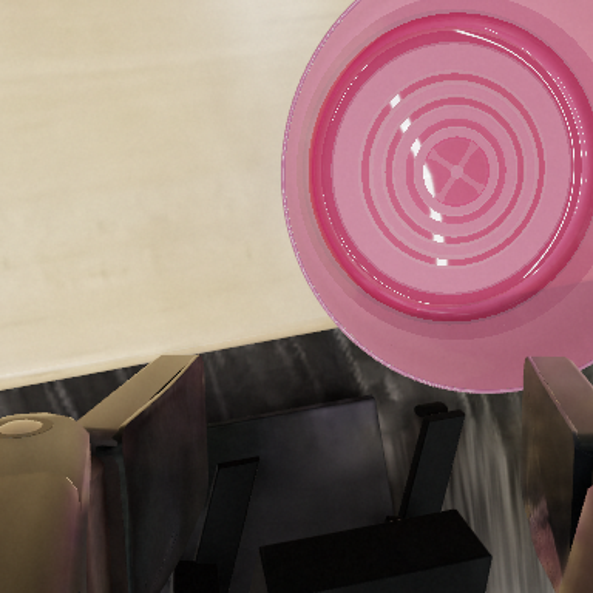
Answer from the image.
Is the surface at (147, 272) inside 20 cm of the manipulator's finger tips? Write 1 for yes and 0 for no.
1
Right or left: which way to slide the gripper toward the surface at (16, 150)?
left
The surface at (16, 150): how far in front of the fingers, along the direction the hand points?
12.3 cm
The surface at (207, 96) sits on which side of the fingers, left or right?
left
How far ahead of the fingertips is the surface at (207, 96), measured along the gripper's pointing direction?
13.5 cm
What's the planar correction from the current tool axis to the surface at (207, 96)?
left by 5.1 cm and up by 5.6 cm
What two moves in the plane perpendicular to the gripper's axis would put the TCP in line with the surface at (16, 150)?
left by 10.3 cm and up by 4.0 cm
